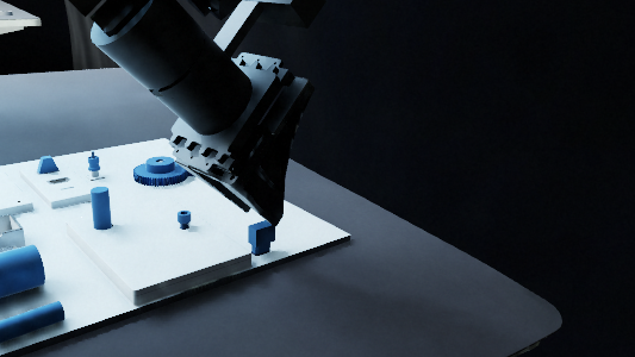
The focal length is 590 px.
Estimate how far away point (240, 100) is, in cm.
42.0
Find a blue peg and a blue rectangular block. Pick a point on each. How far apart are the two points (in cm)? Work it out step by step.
Blue peg: pixel (97, 211), depth ≈ 51.9 cm
Blue rectangular block: pixel (262, 240), depth ≈ 50.9 cm
Difference in the image plane ≈ 14.8 cm
Depth difference = 51.9 − 50.9 = 1.0 cm
Total distance = √(difference in the image plane² + depth difference²) = √(14.8² + 1.0²) = 14.8 cm
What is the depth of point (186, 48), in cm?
38.0
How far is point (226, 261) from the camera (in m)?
0.477
